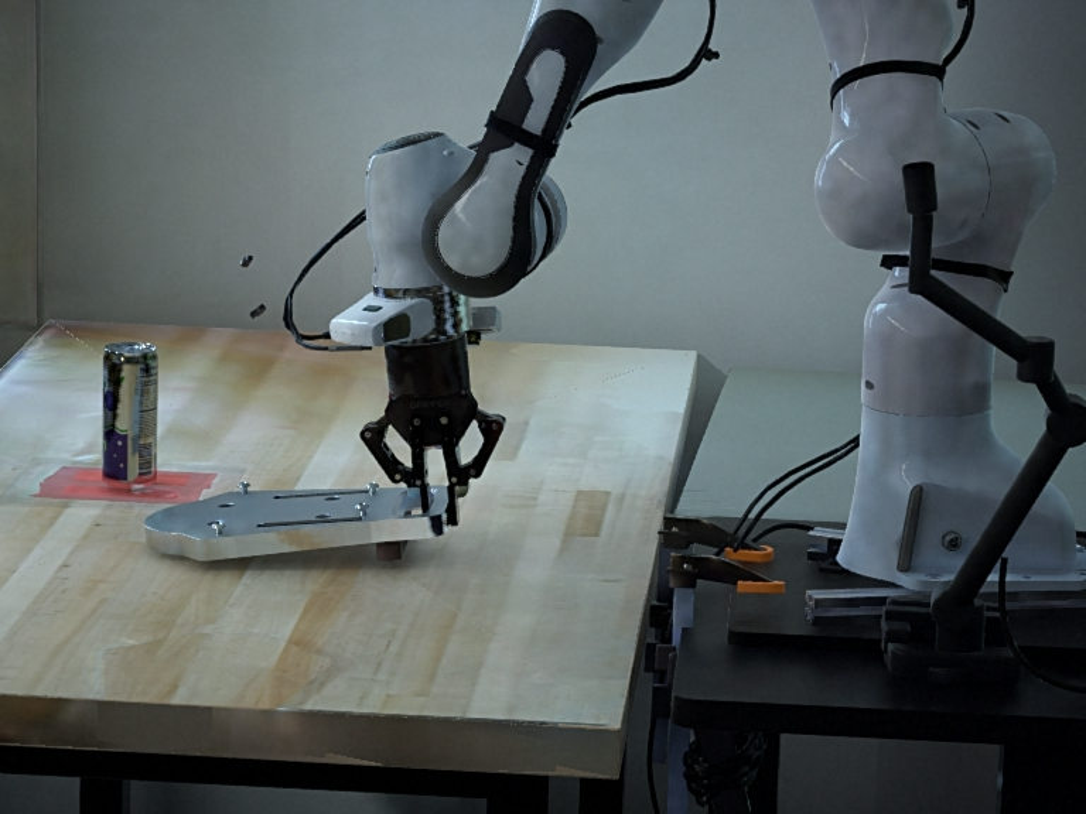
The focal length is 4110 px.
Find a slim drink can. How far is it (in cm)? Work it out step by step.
Position in the image: (125, 363)
Opposite edges: (130, 341), (130, 488)
Apparent span = 488 - 341 = 147 px
Real span ≈ 14.2 cm
Depth = focal length × real span / apparent span = 4110 × 14.2 / 147 = 397.0 cm
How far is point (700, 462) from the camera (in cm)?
421.2
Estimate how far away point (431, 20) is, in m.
4.669
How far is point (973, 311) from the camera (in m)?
3.016
